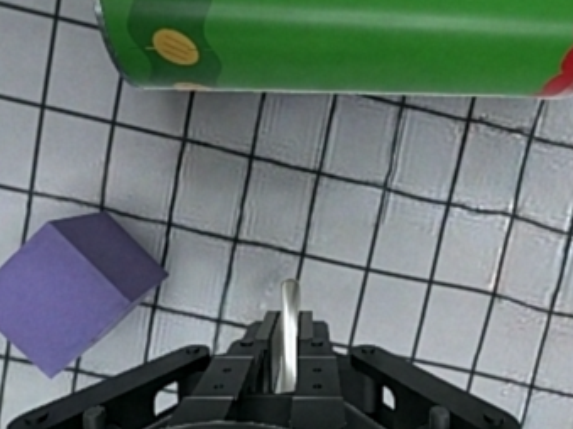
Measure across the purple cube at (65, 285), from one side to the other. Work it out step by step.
Real size ≈ 5.4 cm
Opposite edges: (24, 243), (109, 331)
Size in pixels = sqrt((109 - 24)^2 + (331 - 243)^2) = 122 px
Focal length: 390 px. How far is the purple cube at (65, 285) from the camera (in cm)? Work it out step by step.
Depth = focal length * real size / size in pixels = 390 * 5.4 / 122 = 17.3 cm
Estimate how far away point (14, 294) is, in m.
0.172
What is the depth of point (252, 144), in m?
0.220
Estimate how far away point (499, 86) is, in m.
0.177
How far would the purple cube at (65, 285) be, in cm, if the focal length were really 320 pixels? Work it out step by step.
Depth = focal length * real size / size in pixels = 320 * 5.4 / 122 = 14.2 cm
